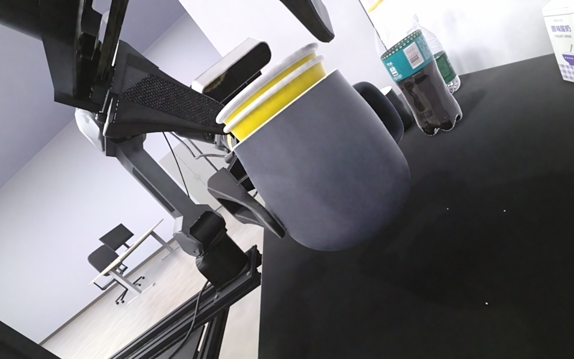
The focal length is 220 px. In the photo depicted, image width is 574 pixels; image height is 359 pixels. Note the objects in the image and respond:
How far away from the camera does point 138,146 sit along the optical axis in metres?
0.45

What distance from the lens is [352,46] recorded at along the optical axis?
67.7cm

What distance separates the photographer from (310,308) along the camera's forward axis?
0.866ft

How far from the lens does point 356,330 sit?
209 mm

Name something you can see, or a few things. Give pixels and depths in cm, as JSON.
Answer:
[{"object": "cola bottle", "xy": [419, 91], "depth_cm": 34.9}, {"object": "gray cup", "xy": [350, 171], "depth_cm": 10.6}]

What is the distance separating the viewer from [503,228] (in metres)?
0.20

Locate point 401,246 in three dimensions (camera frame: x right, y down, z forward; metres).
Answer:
(0.129, 0.075, 0.251)

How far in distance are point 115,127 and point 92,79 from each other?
0.03 meters

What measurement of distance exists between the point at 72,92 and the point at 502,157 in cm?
38.7

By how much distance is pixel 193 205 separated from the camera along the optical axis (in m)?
0.49

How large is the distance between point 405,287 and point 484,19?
50.1 centimetres

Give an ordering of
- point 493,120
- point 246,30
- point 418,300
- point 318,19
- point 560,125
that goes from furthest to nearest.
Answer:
point 246,30, point 493,120, point 560,125, point 418,300, point 318,19

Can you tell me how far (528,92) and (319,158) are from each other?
0.41m

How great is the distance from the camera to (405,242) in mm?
251

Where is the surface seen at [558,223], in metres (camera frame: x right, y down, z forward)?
(0.211, 0.034, 0.172)

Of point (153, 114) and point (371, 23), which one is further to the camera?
point (371, 23)

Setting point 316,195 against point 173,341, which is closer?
point 316,195

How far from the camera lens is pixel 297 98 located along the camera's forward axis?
0.10 meters
